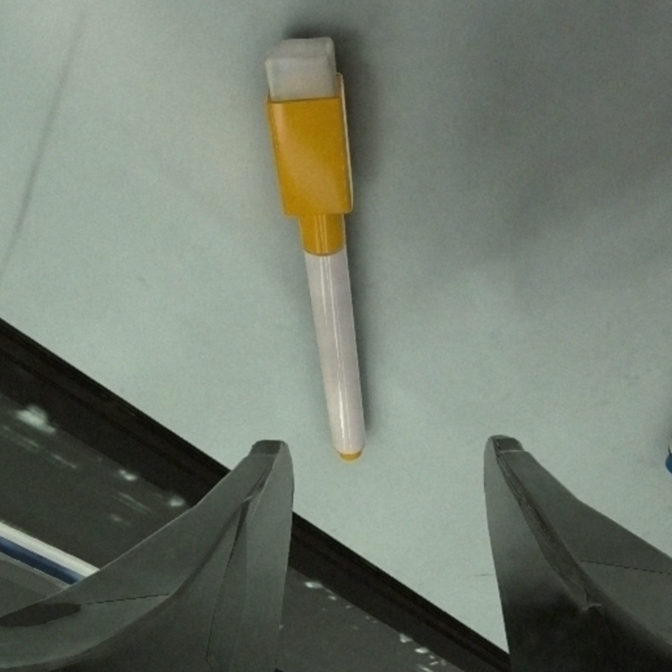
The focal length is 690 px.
What is the depth value of the white pen at column 324, row 286 (cm)? Answer in a sentence.
Answer: It's 15.0 centimeters away.
Where along the depth axis is the spot at pixel column 513, row 532, counting from the camera (cm)? Tell me briefly.
Answer: 11.6 centimeters, roughly.
Tell me the distance between the camera and the spot at pixel column 94, row 511. In cm, please. Tell me briefly.
Answer: Around 21.4 centimeters.
What's the depth to the spot at pixel column 432, row 375 (cm)? Tell me briefly.
Answer: Depth: 18.1 centimeters.
From the camera's point of view, is the spot at pixel column 633, row 413 or the spot at pixel column 269, row 537 farther away? Answer in a sentence.
Answer: The spot at pixel column 633, row 413 is further away.
Tell me the distance between the spot at pixel column 123, row 426 and the white pen at column 324, row 286. In cm, please. Tell me briefly.
Answer: 10.3 centimeters or so.
Depth of the spot at pixel column 123, row 426 from the viewer (cm)? Tell me briefly.
Answer: 21.9 centimeters from the camera.
How far does the spot at pixel column 344, row 319 lie from the point of view of this shot (cm)? Tell me briefly.
Answer: Estimated at 15.8 centimeters.
